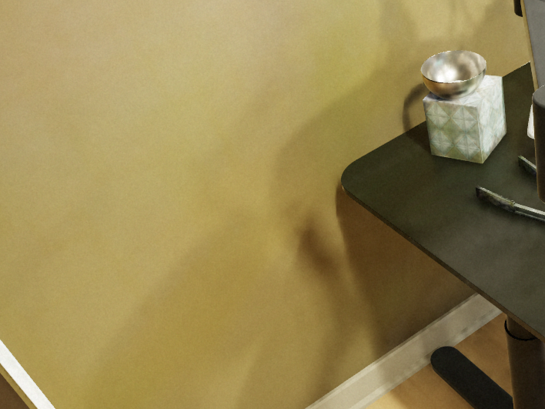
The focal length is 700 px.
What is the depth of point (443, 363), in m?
1.843
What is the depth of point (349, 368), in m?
1.762
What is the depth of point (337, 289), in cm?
161.5
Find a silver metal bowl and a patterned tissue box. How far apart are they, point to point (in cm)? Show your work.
Silver metal bowl: pixel (454, 60), depth ≈ 136.3 cm
Patterned tissue box: pixel (470, 135), depth ≈ 132.4 cm
Offset in the image plane ≈ 15.3 cm
Depth offset = 136.3 − 132.4 = 3.9 cm
Total distance = √(offset in the image plane² + depth offset²) = √(15.3² + 3.9²) = 15.8 cm
